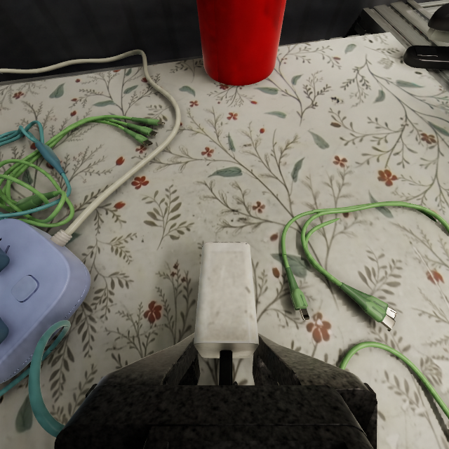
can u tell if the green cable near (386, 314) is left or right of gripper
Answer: right
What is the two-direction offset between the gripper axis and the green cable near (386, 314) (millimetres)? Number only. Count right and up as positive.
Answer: [114, 11]
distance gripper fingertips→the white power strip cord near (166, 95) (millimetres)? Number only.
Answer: 280
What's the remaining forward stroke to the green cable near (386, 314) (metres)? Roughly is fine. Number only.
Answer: 0.02
